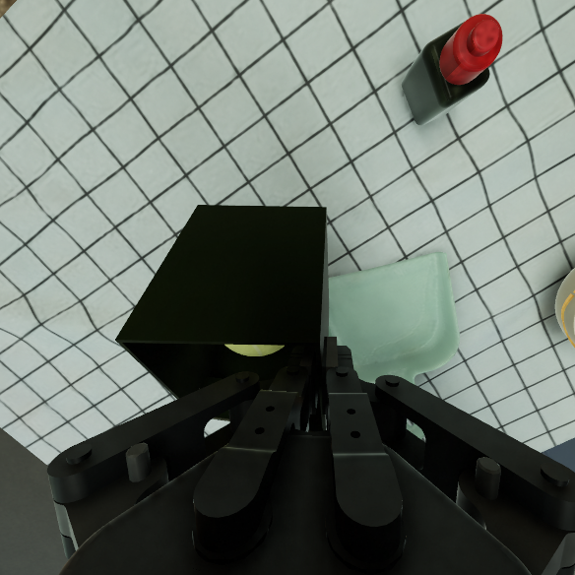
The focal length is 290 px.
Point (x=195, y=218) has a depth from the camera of 180 mm.
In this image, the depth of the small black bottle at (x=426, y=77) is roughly 184 mm.
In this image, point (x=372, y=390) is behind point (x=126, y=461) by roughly 26 mm.
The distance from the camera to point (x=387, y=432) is 98 mm.
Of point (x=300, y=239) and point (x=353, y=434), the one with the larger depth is point (x=300, y=239).
